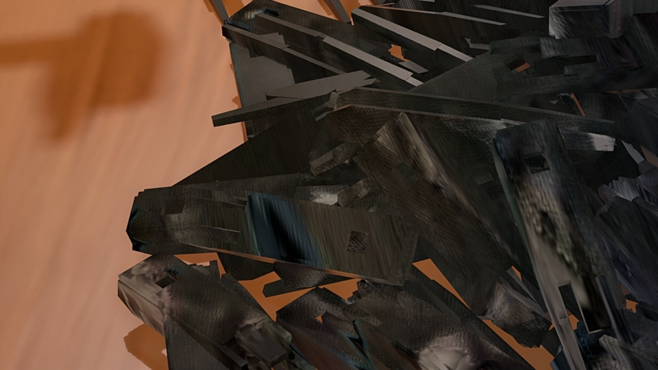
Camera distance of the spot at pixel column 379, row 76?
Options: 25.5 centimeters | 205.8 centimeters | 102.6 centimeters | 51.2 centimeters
51.2 centimeters
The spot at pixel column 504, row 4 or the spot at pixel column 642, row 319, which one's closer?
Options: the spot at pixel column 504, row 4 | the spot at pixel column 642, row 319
the spot at pixel column 642, row 319
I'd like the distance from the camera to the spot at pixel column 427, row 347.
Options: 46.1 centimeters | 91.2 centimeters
46.1 centimeters
